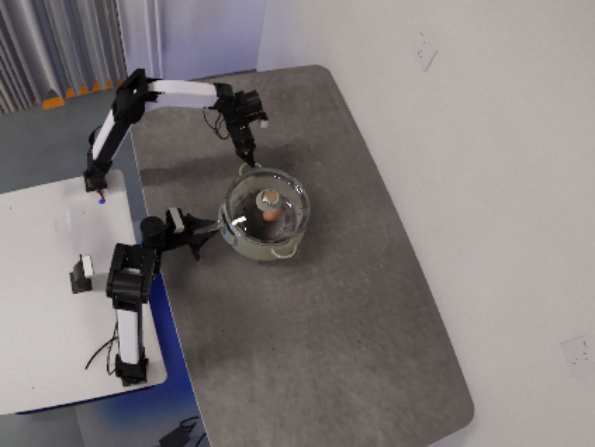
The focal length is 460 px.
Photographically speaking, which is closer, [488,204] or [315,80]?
[488,204]

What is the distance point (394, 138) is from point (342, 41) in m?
0.428

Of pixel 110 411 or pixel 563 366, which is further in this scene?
pixel 110 411

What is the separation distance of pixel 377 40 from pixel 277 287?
807 mm

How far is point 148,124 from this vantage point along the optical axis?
1.465m

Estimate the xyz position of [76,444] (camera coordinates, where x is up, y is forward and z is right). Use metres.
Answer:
(-0.945, 1.647, -0.915)

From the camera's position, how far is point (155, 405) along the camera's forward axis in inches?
70.45

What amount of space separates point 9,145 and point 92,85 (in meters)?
0.570

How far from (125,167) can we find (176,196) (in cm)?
98.3

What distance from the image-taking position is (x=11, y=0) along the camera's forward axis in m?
1.629

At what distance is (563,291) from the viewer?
34.73 inches

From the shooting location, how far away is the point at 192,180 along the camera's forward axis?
55.53 inches

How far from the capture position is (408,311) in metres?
1.364

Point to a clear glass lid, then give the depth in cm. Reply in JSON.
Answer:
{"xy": [262, 208], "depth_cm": 123.1}

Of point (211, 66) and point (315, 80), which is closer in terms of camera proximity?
point (315, 80)

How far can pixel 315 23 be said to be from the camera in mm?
1709

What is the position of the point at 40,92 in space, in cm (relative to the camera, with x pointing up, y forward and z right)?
(70.6, 216.6, -138.7)

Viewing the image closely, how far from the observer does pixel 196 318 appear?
124.2cm

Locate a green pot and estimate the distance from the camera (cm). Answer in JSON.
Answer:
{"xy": [239, 246], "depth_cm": 127.4}
